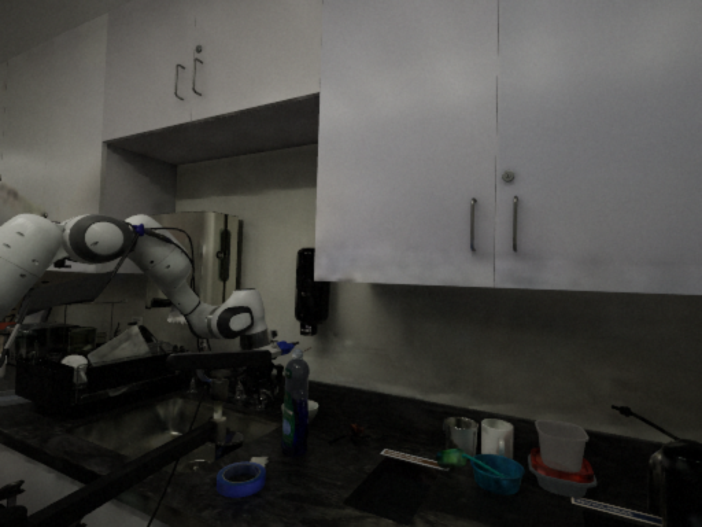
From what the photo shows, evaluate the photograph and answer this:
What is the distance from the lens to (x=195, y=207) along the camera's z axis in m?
1.664

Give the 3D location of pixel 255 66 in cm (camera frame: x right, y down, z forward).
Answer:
(-27.2, -56.2, 110.1)

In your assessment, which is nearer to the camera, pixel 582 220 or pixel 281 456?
pixel 582 220

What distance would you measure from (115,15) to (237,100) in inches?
29.93

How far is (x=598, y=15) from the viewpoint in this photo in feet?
2.348

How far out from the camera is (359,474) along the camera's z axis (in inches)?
36.33

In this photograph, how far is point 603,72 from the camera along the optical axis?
2.323 ft

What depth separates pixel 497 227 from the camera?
782 mm

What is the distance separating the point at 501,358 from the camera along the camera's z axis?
107.5 centimetres

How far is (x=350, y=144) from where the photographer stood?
3.107 feet

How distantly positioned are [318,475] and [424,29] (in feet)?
3.472

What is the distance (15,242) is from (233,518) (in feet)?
2.190

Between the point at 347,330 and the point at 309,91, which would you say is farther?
the point at 347,330

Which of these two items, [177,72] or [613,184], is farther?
[177,72]

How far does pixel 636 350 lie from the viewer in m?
0.935

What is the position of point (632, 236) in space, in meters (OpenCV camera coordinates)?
(0.495, -0.047, 0.677)

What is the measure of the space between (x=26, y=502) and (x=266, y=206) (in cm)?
112.1
